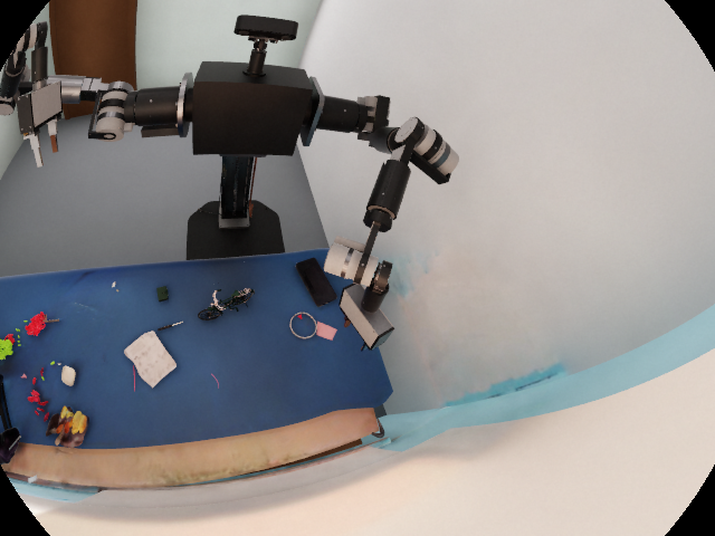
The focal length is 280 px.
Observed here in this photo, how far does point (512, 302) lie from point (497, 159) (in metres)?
0.45

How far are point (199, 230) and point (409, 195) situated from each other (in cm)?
107.0

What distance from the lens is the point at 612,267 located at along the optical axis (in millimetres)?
489

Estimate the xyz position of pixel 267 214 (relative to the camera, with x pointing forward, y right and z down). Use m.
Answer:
(1.523, -0.511, -0.301)

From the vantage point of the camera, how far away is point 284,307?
84.0 cm

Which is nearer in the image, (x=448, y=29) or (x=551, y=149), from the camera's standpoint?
(x=551, y=149)

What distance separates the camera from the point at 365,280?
0.49 meters

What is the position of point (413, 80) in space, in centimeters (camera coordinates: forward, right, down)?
(101.8, 24.5, -81.3)

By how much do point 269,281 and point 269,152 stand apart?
16.42 inches

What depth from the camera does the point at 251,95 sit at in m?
0.62

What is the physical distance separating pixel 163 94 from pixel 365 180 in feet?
3.58

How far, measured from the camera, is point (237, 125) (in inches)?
27.09

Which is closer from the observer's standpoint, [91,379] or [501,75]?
[91,379]

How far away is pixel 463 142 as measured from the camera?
2.853 ft

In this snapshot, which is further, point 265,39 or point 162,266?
point 162,266

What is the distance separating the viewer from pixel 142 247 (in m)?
1.43

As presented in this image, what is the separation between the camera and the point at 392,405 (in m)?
1.46
